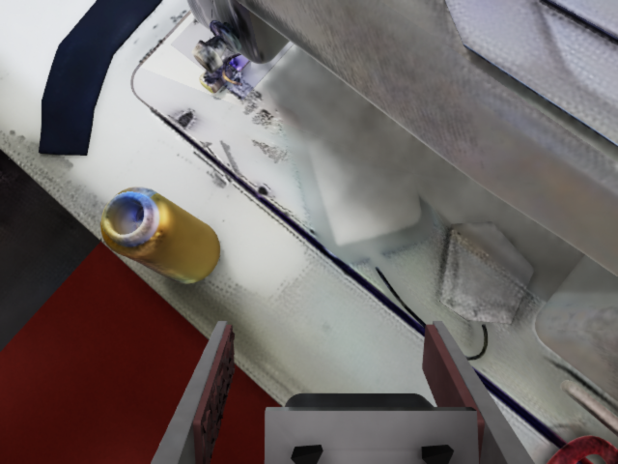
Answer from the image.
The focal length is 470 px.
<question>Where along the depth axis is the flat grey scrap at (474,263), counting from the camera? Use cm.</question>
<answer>33.6 cm</answer>
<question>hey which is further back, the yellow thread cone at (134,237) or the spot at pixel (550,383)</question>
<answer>the spot at pixel (550,383)</answer>
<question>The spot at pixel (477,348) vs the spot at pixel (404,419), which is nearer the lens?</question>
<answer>the spot at pixel (404,419)</answer>
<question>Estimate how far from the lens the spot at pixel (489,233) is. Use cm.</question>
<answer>33.9 cm</answer>
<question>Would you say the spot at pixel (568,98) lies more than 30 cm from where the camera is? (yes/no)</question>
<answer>no</answer>
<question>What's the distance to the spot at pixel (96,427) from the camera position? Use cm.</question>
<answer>73.4 cm</answer>
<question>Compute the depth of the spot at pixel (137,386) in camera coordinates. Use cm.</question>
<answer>74.2 cm</answer>
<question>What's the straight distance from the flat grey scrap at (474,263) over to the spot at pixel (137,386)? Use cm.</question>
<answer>60.2 cm</answer>
